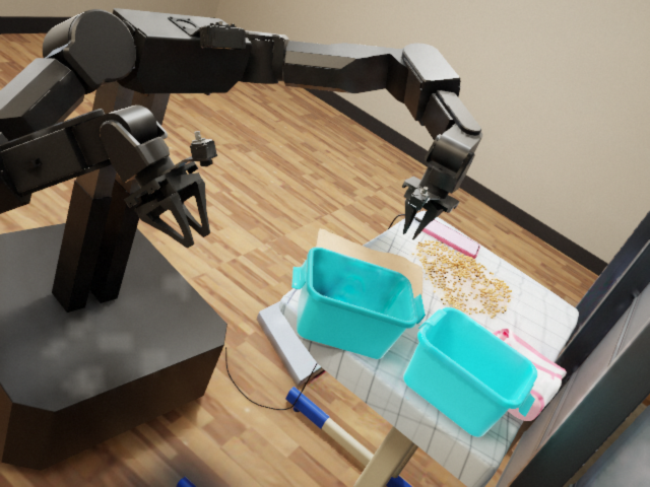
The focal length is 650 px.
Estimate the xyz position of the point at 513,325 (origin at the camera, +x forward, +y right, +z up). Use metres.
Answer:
(1.360, 0.397, -0.172)

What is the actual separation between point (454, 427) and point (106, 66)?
2.724 feet

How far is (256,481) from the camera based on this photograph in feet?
5.662

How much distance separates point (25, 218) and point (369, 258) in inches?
56.44

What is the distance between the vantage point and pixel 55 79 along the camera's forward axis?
3.391 ft

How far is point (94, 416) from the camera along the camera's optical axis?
4.955ft

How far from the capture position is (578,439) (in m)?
1.048

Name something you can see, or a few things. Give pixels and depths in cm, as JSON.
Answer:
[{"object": "teal plastic bin", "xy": [341, 308], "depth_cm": 101.2}, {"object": "pink phone", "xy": [471, 247], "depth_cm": 156.2}]

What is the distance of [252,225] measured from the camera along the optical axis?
8.985 ft

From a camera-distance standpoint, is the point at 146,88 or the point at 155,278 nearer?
the point at 146,88

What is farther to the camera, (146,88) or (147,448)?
(147,448)

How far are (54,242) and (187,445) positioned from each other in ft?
2.224

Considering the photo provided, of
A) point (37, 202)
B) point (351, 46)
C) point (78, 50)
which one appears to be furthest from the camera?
point (37, 202)

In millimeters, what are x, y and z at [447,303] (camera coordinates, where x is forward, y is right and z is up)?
(1325, 251, -124)

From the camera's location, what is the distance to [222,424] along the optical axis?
1836 mm

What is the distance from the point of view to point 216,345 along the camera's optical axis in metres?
1.733

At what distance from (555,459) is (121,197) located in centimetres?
109.4

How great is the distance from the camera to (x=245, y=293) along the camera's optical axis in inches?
92.56
